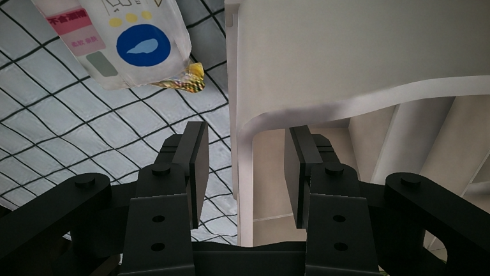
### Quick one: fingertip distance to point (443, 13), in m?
0.085

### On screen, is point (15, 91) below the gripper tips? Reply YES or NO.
NO

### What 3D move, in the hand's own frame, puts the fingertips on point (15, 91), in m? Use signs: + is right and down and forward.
[-0.232, 0.062, 0.281]

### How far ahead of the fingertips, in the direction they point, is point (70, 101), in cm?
28.9

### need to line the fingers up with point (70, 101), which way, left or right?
left

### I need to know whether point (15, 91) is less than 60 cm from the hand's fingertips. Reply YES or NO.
YES

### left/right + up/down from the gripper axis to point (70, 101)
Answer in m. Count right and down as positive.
[-0.181, 0.075]

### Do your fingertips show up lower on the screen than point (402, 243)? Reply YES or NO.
NO

